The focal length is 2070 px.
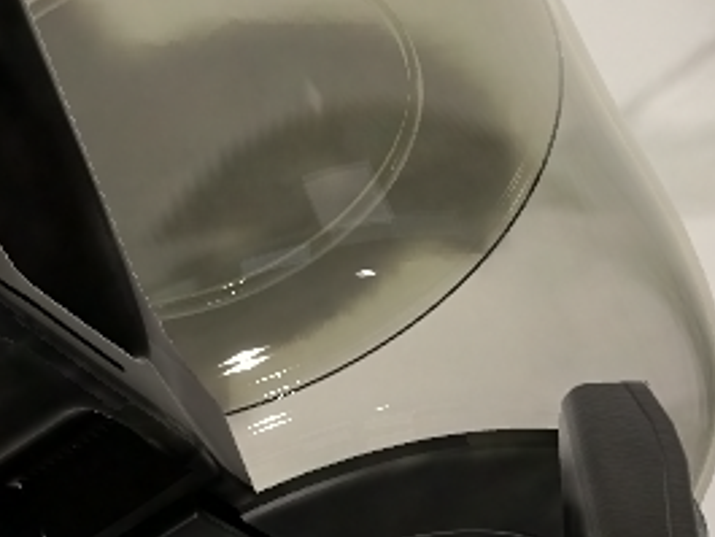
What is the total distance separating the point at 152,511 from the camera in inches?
8.87

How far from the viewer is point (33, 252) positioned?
235mm

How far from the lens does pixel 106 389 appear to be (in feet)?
0.681

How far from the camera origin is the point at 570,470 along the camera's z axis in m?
0.161

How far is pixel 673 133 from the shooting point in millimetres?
365

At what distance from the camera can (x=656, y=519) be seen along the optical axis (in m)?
0.140

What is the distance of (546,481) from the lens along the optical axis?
244 millimetres

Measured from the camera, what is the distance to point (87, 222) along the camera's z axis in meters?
0.233
